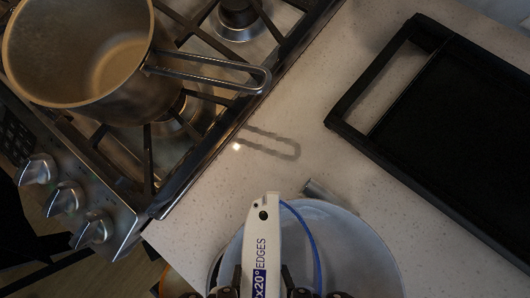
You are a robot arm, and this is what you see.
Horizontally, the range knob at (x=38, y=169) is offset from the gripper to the left.
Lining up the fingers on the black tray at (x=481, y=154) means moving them 31.4 centimeters to the right and 11.0 centimeters up.
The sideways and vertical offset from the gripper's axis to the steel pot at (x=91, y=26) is 23.6 centimeters to the left and 29.2 centimeters up.
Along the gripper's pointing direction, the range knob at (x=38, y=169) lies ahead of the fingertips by 15.1 centimeters.
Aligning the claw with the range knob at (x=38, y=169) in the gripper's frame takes 34.2 centimeters to the left and 9.0 centimeters up.
